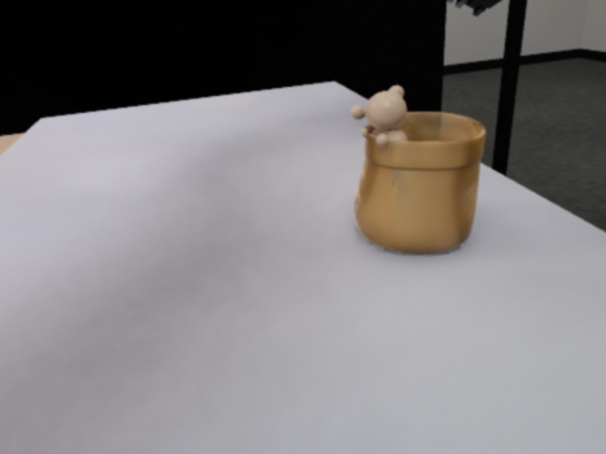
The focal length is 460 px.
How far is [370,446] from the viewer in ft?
0.60

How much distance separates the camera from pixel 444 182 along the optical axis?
28.1 centimetres

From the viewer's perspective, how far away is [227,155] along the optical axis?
0.51 m

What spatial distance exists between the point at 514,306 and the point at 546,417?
0.233ft

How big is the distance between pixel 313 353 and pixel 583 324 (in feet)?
0.45

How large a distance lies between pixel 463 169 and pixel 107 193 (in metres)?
0.33

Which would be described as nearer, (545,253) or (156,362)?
(156,362)

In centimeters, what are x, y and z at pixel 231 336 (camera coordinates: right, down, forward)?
(-3.7, 5.8, 24.8)

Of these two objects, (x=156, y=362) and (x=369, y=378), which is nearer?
(x=369, y=378)

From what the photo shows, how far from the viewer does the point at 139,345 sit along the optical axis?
0.25 meters

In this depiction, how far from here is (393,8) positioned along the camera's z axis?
5.167ft

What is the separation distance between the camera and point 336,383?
214 millimetres

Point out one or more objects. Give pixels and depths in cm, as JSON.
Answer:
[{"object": "tan holder", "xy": [418, 173], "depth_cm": 28.2}]

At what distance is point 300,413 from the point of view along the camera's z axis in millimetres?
201

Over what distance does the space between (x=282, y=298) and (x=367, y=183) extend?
9.5cm

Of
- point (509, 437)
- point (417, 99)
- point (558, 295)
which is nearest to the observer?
point (509, 437)

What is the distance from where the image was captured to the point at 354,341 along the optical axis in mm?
236

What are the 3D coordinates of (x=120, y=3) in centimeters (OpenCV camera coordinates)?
(-53.9, -66.2, 135.0)
